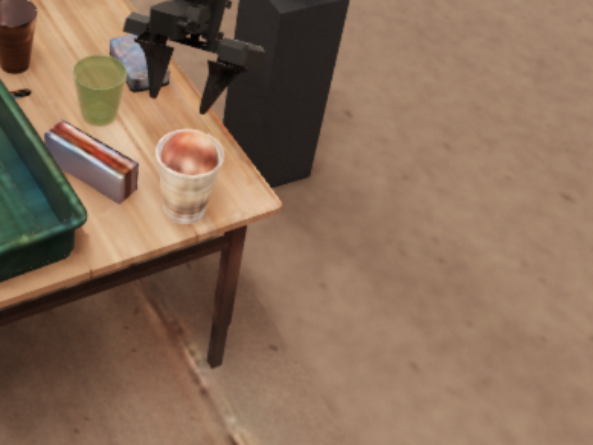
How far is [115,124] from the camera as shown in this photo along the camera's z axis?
1.55 meters

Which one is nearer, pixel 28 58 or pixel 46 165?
pixel 46 165

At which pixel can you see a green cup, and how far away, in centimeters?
(102, 104), 149.4 centimeters

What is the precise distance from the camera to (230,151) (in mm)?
1543

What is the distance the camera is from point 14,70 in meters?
1.58

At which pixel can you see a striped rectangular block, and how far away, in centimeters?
[76, 144], 143.1 centimeters

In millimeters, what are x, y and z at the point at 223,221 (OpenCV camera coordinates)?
(-101, -1, 1446)

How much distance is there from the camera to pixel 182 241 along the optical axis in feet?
4.63

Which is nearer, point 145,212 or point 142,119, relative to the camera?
point 145,212

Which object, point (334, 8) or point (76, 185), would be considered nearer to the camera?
point (76, 185)

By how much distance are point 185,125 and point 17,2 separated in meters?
0.32

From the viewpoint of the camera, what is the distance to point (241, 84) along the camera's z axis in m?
2.01

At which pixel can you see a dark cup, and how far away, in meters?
(8, 14), 1.567 meters

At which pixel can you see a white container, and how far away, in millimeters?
(185,189), 1365 millimeters

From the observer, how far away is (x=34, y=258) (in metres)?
1.31

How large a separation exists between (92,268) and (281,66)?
676 millimetres

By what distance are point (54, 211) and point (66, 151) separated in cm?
9.2

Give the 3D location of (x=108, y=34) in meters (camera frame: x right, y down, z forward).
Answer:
(-0.304, -0.306, 1.687)

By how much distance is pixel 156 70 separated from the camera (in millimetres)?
1354

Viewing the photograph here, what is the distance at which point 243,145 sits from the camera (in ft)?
6.82

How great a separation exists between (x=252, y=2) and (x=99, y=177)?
1.931 feet
